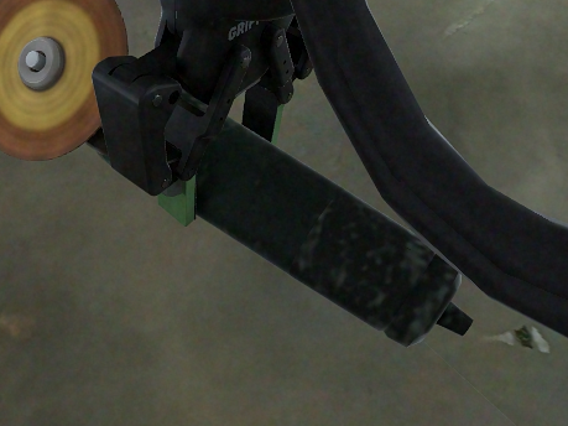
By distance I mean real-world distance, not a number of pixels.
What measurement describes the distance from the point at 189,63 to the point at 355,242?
0.11 m

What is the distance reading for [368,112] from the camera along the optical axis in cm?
14.5

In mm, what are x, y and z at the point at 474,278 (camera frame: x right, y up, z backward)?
(46, -16, -125)

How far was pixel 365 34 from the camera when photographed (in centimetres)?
14.4

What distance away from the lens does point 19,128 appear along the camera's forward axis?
10.56 inches

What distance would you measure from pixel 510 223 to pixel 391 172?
34 millimetres

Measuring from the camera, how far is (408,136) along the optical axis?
140 mm

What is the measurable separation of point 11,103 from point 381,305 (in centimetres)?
23.1

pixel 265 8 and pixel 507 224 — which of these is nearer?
pixel 507 224

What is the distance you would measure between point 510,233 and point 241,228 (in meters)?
0.16

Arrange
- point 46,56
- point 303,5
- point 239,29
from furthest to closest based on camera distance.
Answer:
point 46,56 > point 239,29 > point 303,5

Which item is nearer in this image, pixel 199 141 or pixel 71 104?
pixel 199 141

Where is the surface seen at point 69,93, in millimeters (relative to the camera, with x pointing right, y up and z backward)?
(-117, 65, -261)

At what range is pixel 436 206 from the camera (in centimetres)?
13.1

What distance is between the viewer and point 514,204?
12.5 cm

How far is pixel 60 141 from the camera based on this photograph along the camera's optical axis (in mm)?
260

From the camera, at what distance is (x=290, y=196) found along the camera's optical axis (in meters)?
0.25

